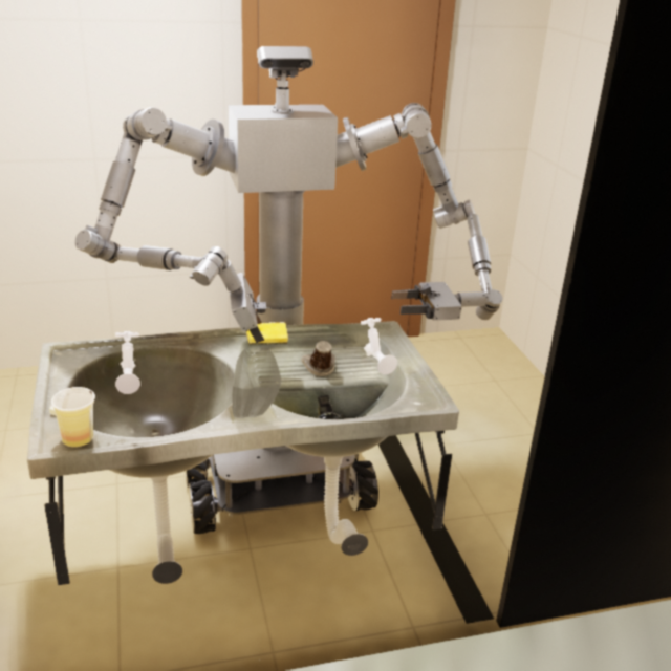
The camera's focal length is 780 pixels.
When you look at this photo, can you tell me which of the two, the pleated vacuum filter at (322,350) or the white wall tap at (384,362), is positioned farther away from the camera that took it? Farther: the pleated vacuum filter
Next, the distance between the pleated vacuum filter at (322,350) and the white wall tap at (384,362). 1.4 feet or so.
What distance is the smoky vacuum dust cup at (253,395) from the camera at? Roughly 6.3 feet from the viewpoint.
Measure how far the smoky vacuum dust cup at (253,395) and point (617,514) are from each other. About 4.0 feet apart.
Is it point (286,158) or point (67,22) that's farther from the camera? I think point (67,22).
Does the camera see point (413,446) from a shorter distance than point (617,514)? (yes/no) no
Could you estimate how far point (148,143) is from the camera? Close to 11.2 feet.
